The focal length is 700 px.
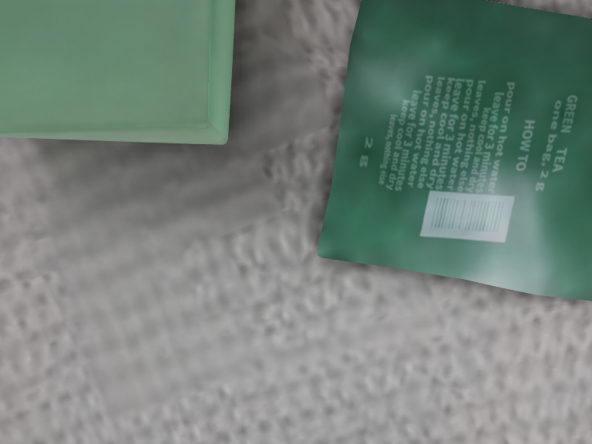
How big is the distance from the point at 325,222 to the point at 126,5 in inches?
3.79

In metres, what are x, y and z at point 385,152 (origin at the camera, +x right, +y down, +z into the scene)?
(0.028, -0.022, 0.222)

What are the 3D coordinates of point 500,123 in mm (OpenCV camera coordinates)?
(63, -30, 218)

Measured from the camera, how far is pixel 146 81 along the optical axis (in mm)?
160

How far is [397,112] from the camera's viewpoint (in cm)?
22.0

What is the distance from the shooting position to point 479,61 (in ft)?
0.713

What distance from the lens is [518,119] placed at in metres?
0.218

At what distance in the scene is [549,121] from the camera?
0.218 metres

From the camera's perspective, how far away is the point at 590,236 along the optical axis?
22.5 centimetres

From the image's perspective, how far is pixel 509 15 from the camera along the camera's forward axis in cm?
21.7

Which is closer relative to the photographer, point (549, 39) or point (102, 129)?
point (102, 129)

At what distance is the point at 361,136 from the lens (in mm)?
223

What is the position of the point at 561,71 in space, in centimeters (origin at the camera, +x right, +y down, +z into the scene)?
(8.2, -4.7, 21.8)

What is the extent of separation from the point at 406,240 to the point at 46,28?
0.404 feet

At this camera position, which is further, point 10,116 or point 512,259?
point 512,259

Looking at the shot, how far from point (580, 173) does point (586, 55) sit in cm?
3.6

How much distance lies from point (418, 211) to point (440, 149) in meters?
0.020

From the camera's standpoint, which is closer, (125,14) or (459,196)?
(125,14)

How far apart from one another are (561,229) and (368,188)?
0.063m

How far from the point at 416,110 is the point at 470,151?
0.069ft

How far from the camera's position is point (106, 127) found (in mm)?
162
